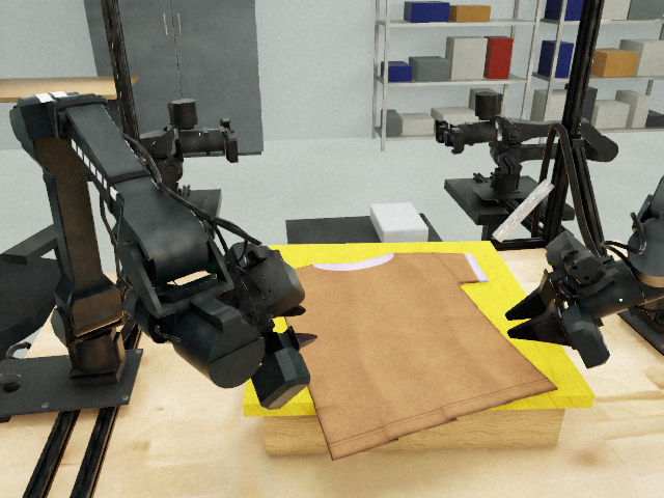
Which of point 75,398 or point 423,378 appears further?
point 75,398

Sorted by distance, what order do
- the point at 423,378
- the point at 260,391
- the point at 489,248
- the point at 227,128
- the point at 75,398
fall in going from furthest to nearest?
the point at 227,128 > the point at 489,248 > the point at 75,398 > the point at 423,378 > the point at 260,391

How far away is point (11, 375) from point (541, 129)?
129.9 centimetres

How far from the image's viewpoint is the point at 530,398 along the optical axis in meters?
0.655

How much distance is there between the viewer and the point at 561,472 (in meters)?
0.681

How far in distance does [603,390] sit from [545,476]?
212 mm

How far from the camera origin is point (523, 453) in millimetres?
709

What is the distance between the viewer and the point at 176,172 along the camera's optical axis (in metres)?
1.353

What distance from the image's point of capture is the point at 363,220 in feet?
4.696

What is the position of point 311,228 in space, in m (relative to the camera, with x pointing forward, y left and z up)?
(1.385, 0.051, 0.051)

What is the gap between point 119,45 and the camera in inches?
36.57

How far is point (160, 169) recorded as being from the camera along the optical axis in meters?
1.346

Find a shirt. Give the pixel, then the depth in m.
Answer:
(368, 352), 0.725 m

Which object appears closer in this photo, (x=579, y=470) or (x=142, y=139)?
(x=579, y=470)

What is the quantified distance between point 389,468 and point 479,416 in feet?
0.430

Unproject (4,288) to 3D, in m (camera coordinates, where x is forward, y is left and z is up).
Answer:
(1.626, 0.972, -0.119)

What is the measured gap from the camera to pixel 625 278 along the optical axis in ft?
2.021

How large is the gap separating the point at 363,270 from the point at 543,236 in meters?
0.539
